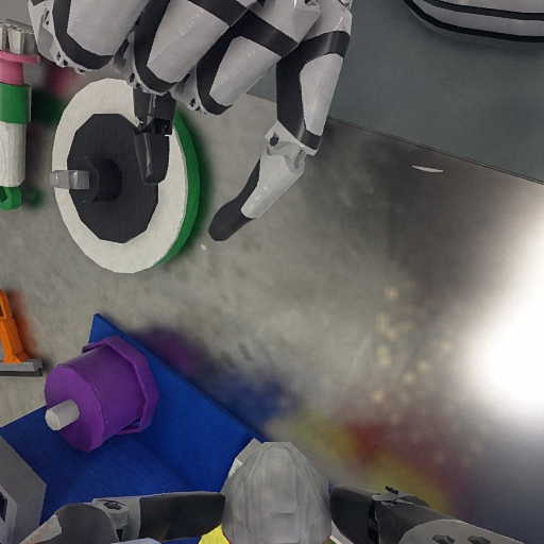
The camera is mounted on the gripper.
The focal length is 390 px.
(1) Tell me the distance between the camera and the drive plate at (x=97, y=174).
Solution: 26.3 cm.
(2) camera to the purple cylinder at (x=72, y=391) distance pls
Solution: 30.1 cm.
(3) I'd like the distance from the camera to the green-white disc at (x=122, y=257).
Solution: 30.1 cm.
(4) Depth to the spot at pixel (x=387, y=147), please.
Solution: 21.0 cm.
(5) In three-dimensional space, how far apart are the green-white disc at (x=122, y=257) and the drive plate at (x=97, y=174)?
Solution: 6.7 cm.
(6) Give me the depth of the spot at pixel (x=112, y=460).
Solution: 32.8 cm.
